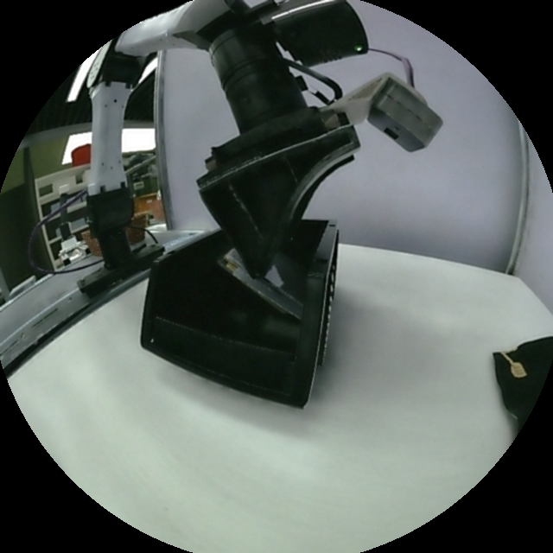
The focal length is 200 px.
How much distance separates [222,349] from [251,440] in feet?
0.190

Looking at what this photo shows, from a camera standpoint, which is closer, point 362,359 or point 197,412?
point 197,412

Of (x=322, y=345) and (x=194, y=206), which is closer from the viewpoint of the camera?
(x=322, y=345)

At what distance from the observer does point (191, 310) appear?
0.159 meters

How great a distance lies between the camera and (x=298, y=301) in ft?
0.526

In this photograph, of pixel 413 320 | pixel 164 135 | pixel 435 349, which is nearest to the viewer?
pixel 435 349

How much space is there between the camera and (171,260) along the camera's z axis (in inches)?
5.32

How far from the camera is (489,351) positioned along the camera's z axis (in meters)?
0.100

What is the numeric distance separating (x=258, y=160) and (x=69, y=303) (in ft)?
1.315

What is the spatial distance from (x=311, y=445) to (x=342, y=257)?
0.927 ft

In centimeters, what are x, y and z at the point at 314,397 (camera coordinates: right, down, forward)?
(2.4, 7.8, 11.1)

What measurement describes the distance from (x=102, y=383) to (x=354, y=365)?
0.694ft

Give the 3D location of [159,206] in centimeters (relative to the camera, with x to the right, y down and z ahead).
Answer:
(-71.6, -43.1, 102.0)

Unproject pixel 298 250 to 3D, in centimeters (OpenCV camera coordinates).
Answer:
(2.6, -3.1, 22.9)

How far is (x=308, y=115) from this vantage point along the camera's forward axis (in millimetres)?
85

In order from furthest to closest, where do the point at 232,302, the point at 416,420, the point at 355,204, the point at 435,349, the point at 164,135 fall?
the point at 164,135, the point at 355,204, the point at 232,302, the point at 435,349, the point at 416,420

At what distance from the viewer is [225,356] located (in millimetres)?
98

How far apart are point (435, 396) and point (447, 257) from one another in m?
0.352

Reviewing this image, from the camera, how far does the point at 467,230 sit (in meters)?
0.262

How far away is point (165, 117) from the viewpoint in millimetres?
469

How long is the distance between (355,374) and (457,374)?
0.297 ft

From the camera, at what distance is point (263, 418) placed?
99 mm

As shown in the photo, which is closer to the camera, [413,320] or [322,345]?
[322,345]
